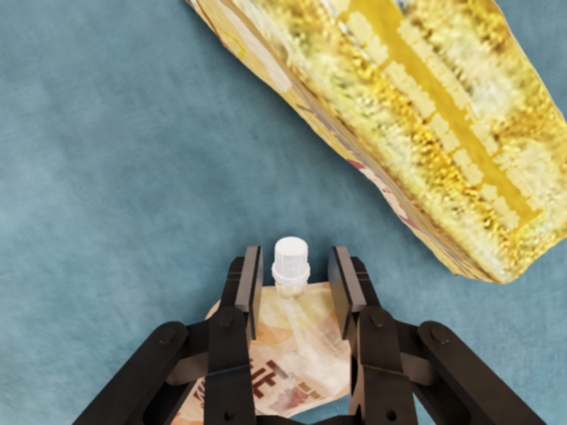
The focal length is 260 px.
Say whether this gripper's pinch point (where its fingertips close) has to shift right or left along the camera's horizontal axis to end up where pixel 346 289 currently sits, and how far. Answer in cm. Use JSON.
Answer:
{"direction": "right", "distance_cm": 1.9}

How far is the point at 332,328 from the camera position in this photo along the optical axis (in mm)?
141

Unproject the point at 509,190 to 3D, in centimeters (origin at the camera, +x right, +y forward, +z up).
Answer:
(7.4, 8.5, 0.7)

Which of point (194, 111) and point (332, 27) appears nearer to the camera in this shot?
point (332, 27)

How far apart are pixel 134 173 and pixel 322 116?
98 mm

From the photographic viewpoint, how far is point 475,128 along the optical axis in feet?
0.26

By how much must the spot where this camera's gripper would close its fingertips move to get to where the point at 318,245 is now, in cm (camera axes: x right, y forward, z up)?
(1.3, 1.6, 0.9)

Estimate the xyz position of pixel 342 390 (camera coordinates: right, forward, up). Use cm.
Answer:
(3.7, 16.4, -11.2)

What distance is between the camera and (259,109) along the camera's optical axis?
0.12 meters

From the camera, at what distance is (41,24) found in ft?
0.37

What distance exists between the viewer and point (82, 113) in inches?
4.85

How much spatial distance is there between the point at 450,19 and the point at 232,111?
0.09 metres

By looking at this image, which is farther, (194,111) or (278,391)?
(278,391)

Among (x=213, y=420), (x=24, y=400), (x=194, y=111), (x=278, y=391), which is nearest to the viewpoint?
(x=213, y=420)

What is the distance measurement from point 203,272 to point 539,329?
0.21 m

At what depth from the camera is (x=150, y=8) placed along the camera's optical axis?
11.1 centimetres

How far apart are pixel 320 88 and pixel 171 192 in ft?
0.31

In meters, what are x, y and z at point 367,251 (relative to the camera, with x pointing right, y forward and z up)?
(0.047, 0.146, -0.022)

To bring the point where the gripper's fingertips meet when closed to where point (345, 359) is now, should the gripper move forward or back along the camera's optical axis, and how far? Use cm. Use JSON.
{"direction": "forward", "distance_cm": 2.0}

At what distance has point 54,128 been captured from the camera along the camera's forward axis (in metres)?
0.12

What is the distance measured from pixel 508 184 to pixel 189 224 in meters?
0.14

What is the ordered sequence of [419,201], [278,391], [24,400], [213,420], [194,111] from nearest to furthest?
[213,420] → [419,201] → [194,111] → [278,391] → [24,400]

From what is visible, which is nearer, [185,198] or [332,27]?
[332,27]

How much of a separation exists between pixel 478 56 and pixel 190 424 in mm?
218

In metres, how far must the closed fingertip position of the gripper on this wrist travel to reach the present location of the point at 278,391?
0.08

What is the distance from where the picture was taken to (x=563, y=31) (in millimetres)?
115

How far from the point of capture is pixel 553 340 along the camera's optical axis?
166 mm
